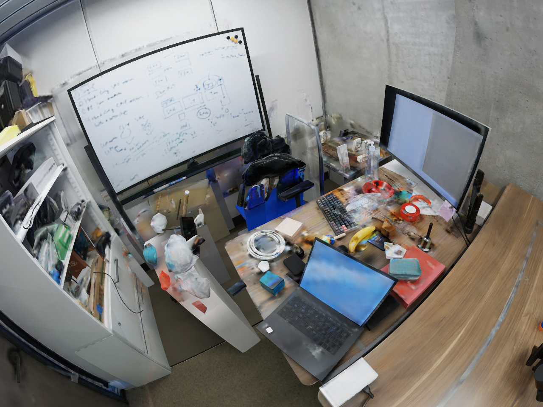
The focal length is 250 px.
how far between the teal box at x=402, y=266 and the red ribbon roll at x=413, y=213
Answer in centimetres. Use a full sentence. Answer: The distance from the teal box at x=402, y=266 to the red ribbon roll at x=413, y=213 is 35.8 centimetres.
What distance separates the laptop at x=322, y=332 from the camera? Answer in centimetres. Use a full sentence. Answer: The estimated depth of the laptop at x=322, y=332 from the camera is 70.2 centimetres.
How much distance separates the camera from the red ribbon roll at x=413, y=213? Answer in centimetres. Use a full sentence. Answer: The red ribbon roll at x=413, y=213 appears at a camera distance of 99.8 centimetres.
